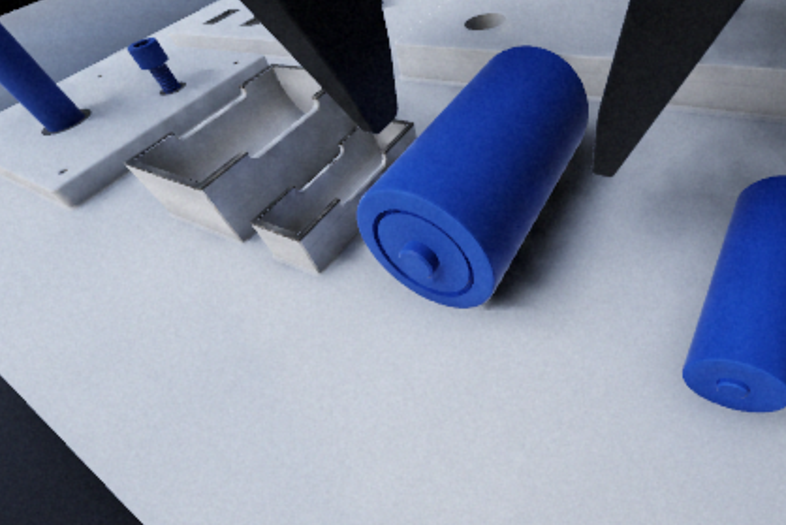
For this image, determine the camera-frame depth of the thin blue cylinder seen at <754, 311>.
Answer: 6.2 centimeters
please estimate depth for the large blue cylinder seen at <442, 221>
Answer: 6.5 centimeters
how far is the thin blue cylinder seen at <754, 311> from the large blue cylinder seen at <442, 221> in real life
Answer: 5.4 centimeters
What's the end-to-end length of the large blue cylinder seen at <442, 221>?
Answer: 6.3 centimeters
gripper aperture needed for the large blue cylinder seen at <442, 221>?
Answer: 3.0 centimeters
